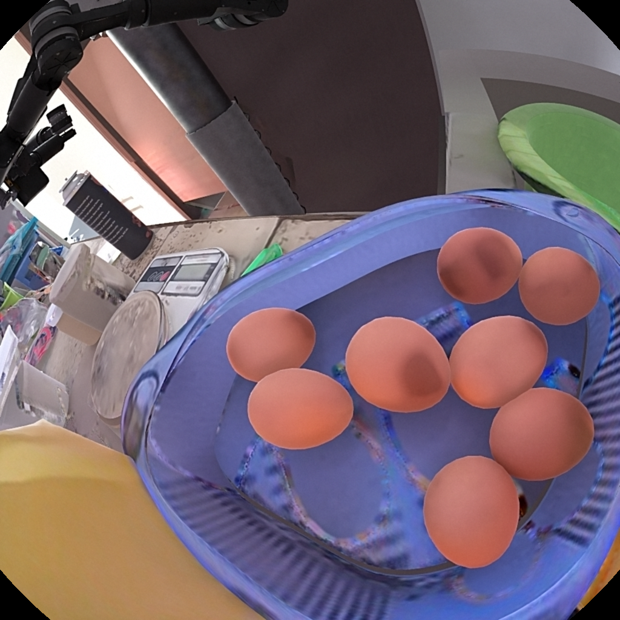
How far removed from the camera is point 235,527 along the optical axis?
0.11 m

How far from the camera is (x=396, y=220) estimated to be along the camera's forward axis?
0.505 ft

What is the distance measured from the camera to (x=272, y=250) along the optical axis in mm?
239

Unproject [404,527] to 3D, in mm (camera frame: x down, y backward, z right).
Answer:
(112, -107, 48)

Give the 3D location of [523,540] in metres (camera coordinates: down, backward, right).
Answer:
(0.114, -0.073, 0.105)

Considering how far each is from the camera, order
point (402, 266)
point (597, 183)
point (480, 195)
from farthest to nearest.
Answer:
point (597, 183) → point (402, 266) → point (480, 195)

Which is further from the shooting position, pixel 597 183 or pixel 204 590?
pixel 597 183

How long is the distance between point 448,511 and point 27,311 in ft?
3.15

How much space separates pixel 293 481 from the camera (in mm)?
140

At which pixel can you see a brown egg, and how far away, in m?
(380, 361), 0.112 m

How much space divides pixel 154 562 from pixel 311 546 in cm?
8.6

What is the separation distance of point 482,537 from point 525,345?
3.12 inches

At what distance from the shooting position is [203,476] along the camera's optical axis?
5.59 inches

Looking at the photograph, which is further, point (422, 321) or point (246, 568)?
point (422, 321)

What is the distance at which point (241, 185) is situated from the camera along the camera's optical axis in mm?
783

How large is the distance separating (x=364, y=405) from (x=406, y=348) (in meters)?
0.05

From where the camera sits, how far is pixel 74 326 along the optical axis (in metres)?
0.30

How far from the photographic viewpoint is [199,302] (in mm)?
241
